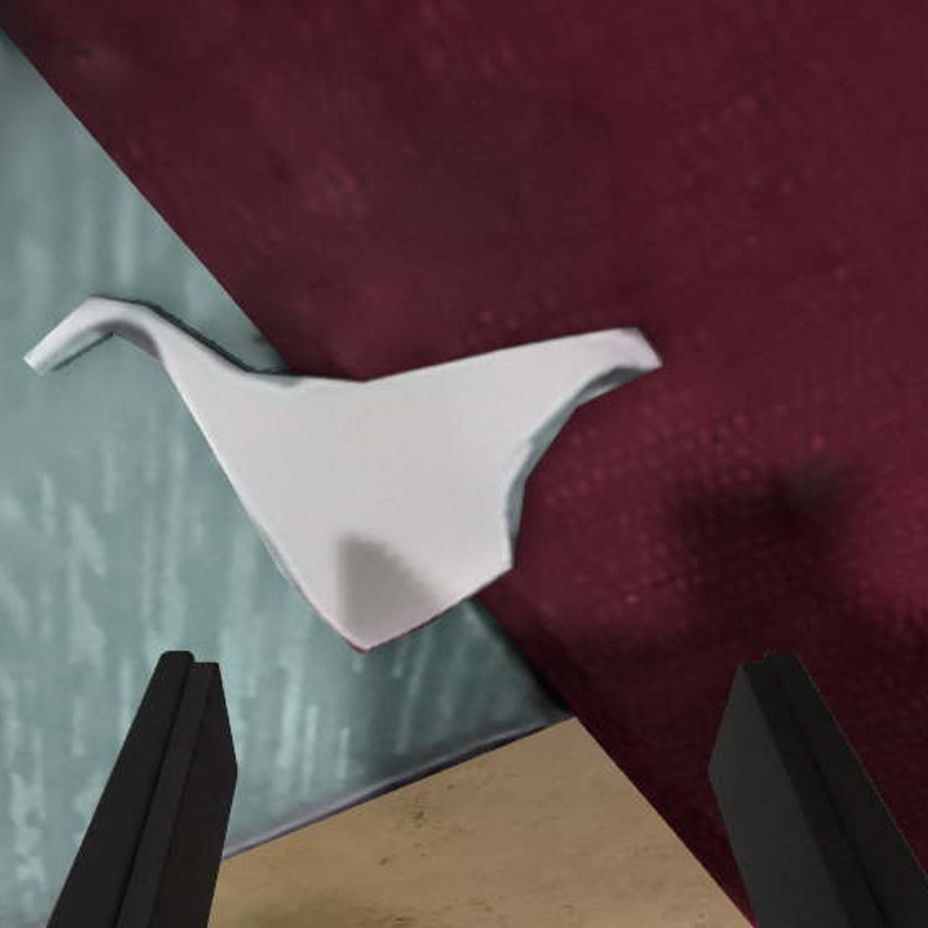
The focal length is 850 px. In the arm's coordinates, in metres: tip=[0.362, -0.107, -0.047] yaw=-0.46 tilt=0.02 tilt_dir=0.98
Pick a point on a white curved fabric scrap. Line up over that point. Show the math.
White curved fabric scrap: pixel (304, 452)
Spot straight below the gripper: (460, 505)
Gap right in the image ≈ -0.026 m
Gap up in the image ≈ 0.012 m
Image right, in the arm's axes = (cos(yaw), sin(yaw)) = (cos(-0.46), sin(-0.46)) = (0.896, -0.444)
Image up, in the arm's axes = (-sin(yaw), cos(yaw)) = (0.444, 0.896)
Move = gap right × image right + gap up × image up = -0.026 × (0.896, -0.444) + 0.012 × (0.444, 0.896) = (-0.018, 0.022) m
Goal = tip + move = (0.362, -0.107) + (-0.018, 0.022) = (0.344, -0.085) m
Length of the move = √((-0.018)² + 0.022²) = 0.028 m
Already lined up (within 0.02 m)? 0.028 ≥ 0.02, so no
